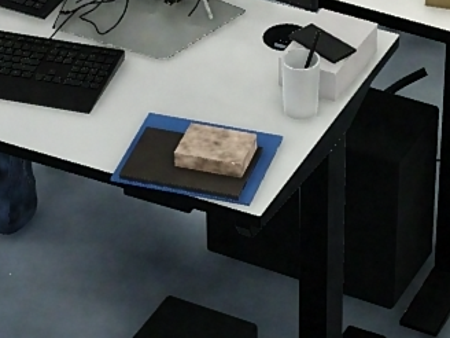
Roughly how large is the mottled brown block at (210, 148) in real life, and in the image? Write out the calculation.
Real span ~ 12.7 cm
Edge pixels: (179, 143), (252, 156)
Apparent span = sqrt((252 - 179)**2 + (156 - 143)**2) = 74 px
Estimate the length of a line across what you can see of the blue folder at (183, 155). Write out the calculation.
Real span ~ 25.2 cm
Edge pixels: (129, 146), (267, 171)
Apparent span = sqrt((267 - 129)**2 + (171 - 146)**2) = 140 px
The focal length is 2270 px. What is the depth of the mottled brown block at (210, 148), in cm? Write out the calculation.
Distance = focal length * real span / apparent span = 2270 * 12.7 / 74 = 389.6 cm
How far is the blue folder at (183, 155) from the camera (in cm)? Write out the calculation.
Distance = focal length * real span / apparent span = 2270 * 25.2 / 140 = 408.6 cm
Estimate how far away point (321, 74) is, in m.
4.078
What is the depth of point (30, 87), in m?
4.112
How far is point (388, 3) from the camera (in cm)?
438.0
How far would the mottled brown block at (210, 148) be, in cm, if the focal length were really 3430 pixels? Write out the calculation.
Distance = focal length * real span / apparent span = 3430 * 12.7 / 74 = 588.7 cm
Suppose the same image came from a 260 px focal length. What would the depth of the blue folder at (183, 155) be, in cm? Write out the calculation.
Distance = focal length * real span / apparent span = 260 * 25.2 / 140 = 46.8 cm
